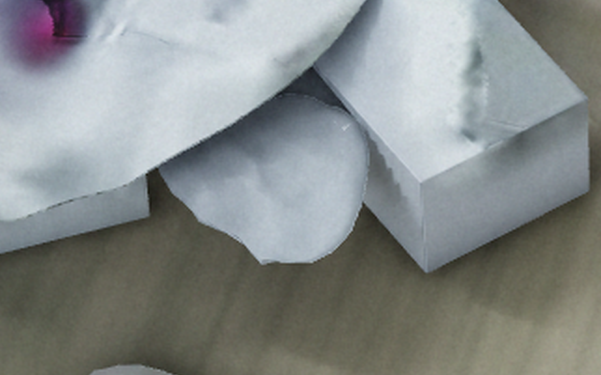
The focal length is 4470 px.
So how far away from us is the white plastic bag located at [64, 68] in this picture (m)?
1.96 meters.
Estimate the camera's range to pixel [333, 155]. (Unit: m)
1.94 meters.
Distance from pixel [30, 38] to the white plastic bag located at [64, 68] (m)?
0.03 meters.
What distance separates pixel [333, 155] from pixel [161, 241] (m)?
0.11 meters.
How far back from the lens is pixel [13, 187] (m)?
1.92 meters.
